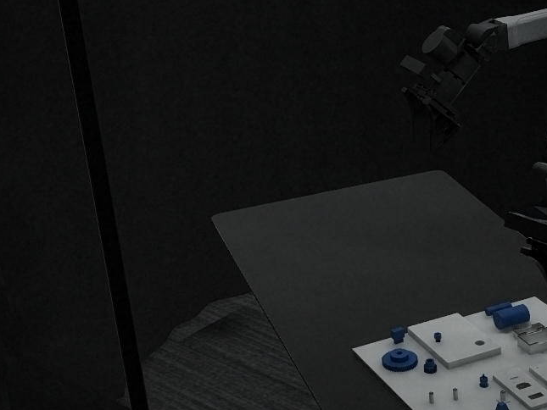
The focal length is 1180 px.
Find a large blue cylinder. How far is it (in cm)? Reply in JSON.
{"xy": [515, 315], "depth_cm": 214.7}
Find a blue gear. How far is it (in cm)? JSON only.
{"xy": [393, 364], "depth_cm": 207.7}
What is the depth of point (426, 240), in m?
2.572
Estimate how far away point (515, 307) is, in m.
2.158
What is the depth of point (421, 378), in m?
2.042
